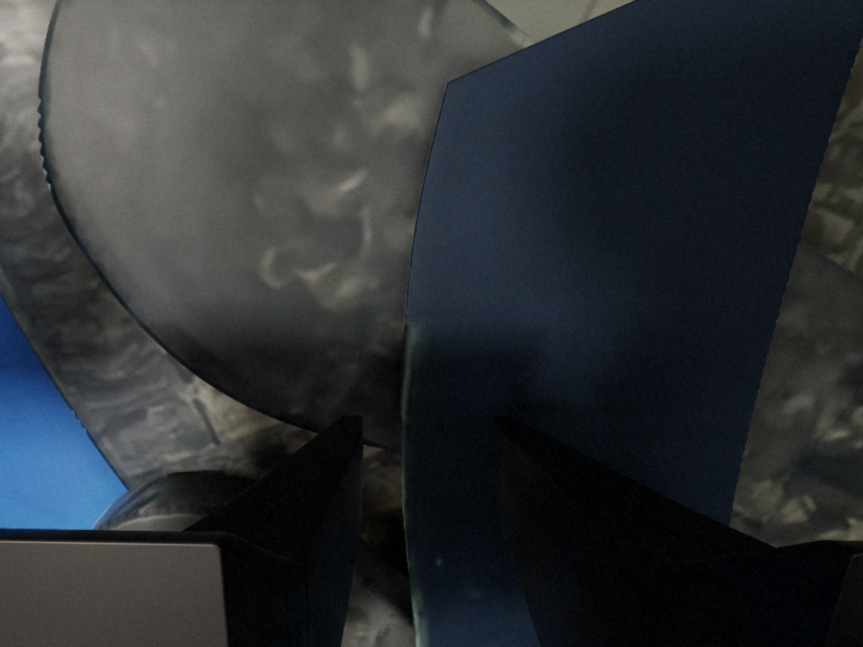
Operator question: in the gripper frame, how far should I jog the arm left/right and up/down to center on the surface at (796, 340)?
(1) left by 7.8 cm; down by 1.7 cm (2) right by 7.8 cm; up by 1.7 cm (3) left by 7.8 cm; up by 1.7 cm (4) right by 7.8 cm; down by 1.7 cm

2

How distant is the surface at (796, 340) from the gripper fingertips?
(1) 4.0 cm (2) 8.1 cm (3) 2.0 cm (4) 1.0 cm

2

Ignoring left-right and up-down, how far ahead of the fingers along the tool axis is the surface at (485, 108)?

0.9 cm

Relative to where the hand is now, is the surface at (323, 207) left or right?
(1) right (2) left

2

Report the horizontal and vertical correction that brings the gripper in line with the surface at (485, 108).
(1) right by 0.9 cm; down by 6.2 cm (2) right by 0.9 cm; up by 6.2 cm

2

